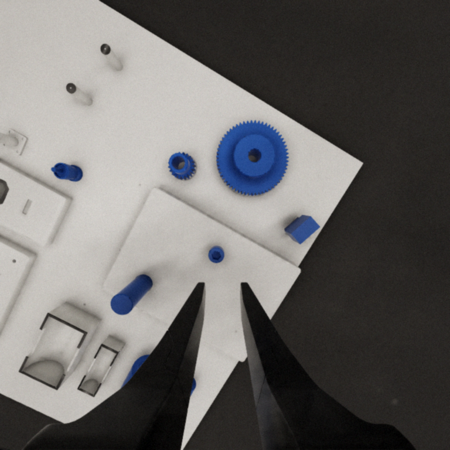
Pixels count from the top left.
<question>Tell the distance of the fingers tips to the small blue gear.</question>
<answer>The small blue gear is 10.1 centimetres away.</answer>
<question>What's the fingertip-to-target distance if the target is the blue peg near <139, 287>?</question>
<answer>About 7.5 centimetres straight-line.</answer>
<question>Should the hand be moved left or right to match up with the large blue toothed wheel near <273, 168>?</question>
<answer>Right.</answer>
